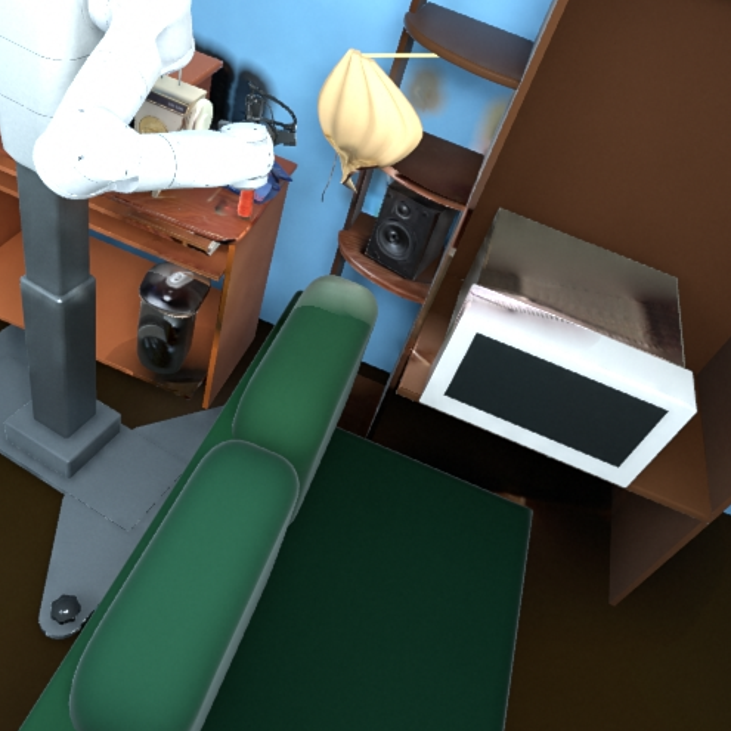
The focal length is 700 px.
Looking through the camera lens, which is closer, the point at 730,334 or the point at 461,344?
the point at 461,344

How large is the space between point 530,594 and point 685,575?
22.51 inches

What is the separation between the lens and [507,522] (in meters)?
1.691

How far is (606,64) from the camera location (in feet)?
5.420

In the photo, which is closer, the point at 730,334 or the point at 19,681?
the point at 19,681

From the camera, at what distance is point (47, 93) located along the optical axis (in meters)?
1.127

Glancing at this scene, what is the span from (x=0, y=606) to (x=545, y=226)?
1.659 m

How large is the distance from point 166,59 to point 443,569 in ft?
3.785

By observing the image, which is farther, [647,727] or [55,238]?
[647,727]

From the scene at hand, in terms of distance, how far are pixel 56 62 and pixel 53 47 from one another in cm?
2.4

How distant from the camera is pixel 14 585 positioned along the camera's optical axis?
5.426 feet

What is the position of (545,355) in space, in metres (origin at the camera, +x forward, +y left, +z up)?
(1.522, -0.390, 0.023)

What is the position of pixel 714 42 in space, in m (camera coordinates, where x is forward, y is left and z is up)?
(1.565, -0.778, 0.723)

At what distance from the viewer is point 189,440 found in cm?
201.4

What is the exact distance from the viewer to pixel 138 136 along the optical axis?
96.6 centimetres

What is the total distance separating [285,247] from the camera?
2286 mm

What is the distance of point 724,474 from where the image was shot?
1.756m
